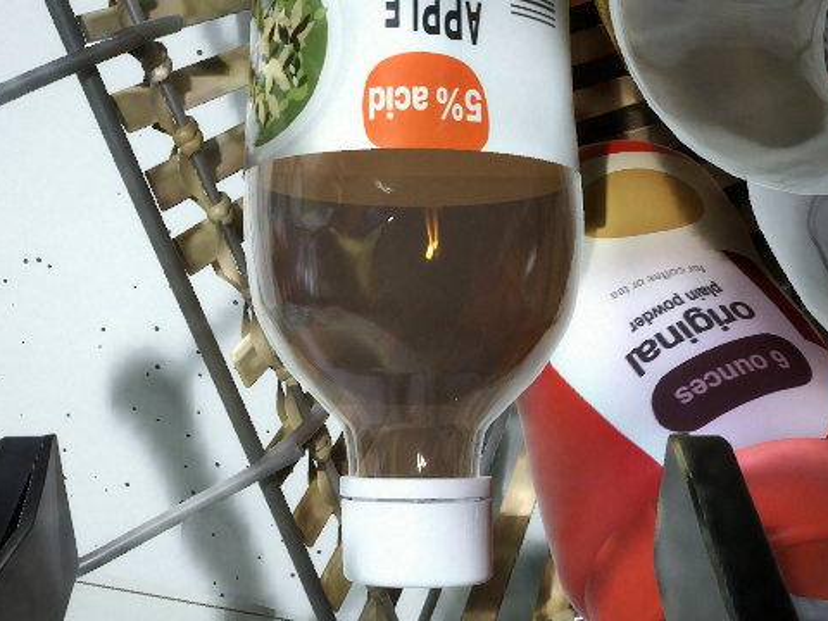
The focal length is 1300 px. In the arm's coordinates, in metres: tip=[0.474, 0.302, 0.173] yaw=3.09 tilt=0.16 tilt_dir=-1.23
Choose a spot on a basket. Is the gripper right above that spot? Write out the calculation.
Basket: at (118, 35)
Spot straight below the gripper: (406, 250)
Error right in the picture ~ -0.056 m
Error up in the picture ~ 0.033 m
Picture right, in the arm's axes = (cos(yaw), sin(yaw)) = (cos(3.09), sin(3.09)) = (-0.999, 0.052)
Picture up, in the arm's axes = (-sin(yaw), cos(yaw)) = (-0.052, -0.999)
Move = error right * picture right + error up * picture up = -0.056 * (-0.999, 0.052) + 0.033 * (-0.052, -0.999) = (0.054, -0.036) m
Goal = tip + move = (0.474, 0.302) + (0.054, -0.036) = (0.528, 0.266) m
Distance to move = sqrt(0.054**2 + (-0.036)**2) = 0.065 m
Lined up (within 0.02 m)? 0.065 >= 0.02, so no
